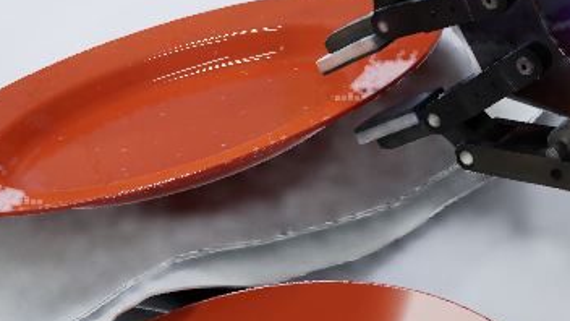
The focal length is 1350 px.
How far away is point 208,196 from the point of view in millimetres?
570

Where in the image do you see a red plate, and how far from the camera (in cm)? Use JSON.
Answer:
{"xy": [94, 117], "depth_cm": 68.3}

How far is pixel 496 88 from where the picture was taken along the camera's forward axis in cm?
47.8

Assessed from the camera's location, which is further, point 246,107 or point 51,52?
point 51,52

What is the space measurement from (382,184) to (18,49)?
1.075 feet

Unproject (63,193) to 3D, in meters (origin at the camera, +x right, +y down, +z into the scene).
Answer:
(-0.087, 0.013, 0.537)

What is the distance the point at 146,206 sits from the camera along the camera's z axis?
562 mm

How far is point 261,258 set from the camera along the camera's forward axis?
0.53 m

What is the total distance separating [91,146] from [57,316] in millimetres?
121

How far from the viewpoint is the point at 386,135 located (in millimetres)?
536

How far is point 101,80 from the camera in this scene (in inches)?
27.70

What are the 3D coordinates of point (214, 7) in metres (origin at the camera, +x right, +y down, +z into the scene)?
(-0.040, -0.087, 0.770)

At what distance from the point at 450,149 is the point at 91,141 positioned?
0.18 metres

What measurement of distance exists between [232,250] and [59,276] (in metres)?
0.08

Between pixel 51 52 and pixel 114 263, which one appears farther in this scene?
pixel 51 52

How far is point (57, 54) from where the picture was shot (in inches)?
31.26

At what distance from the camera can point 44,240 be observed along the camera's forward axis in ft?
1.89

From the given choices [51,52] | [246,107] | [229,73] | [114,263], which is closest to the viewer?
[114,263]
